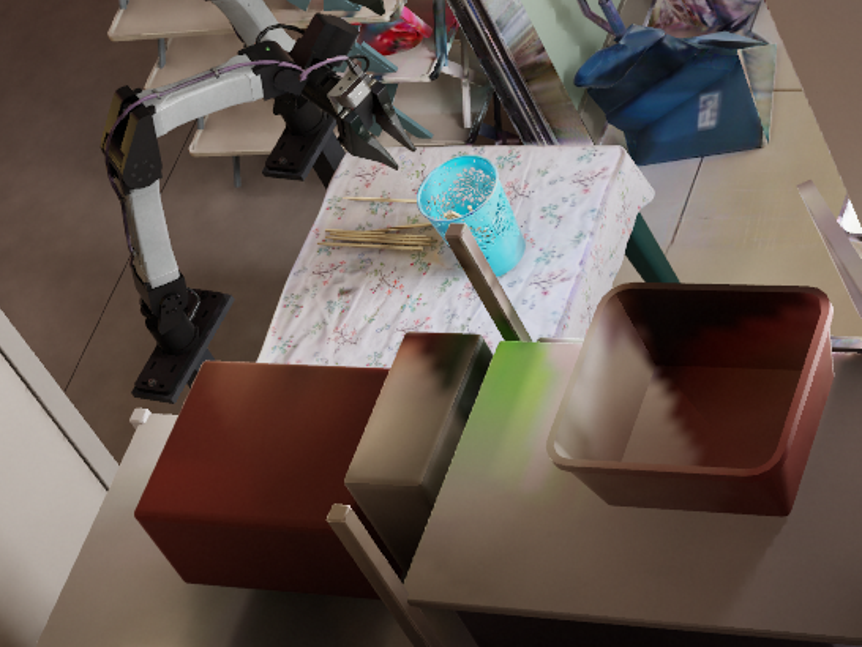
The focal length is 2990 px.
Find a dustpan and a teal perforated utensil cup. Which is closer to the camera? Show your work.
Dustpan: at (693, 131), depth ≈ 516.7 cm
Teal perforated utensil cup: at (498, 258), depth ≈ 450.1 cm
Compare the depths: 450.1 < 516.7
Closer to the camera: teal perforated utensil cup
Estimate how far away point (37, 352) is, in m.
5.488
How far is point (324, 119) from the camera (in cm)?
487.8
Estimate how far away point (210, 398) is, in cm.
328.5
